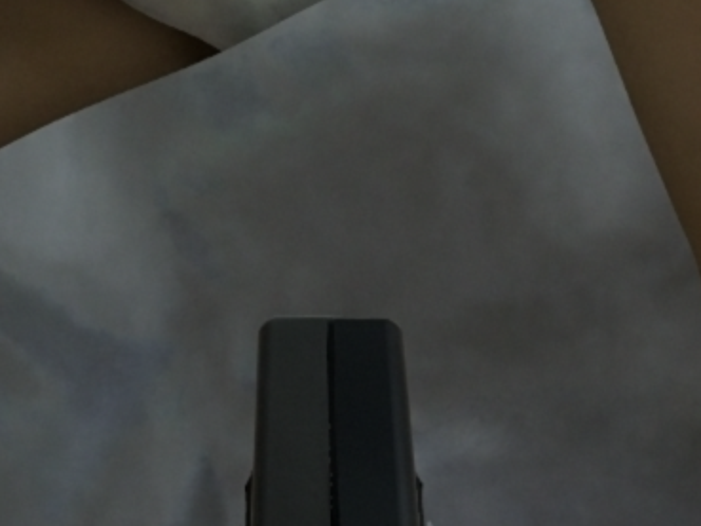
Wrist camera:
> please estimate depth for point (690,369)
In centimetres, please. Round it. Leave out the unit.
22
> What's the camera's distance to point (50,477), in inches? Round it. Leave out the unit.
9
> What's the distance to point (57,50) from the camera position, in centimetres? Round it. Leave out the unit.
24
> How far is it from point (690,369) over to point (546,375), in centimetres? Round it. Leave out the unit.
2
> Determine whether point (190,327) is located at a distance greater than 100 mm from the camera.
yes
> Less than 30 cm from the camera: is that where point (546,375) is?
yes
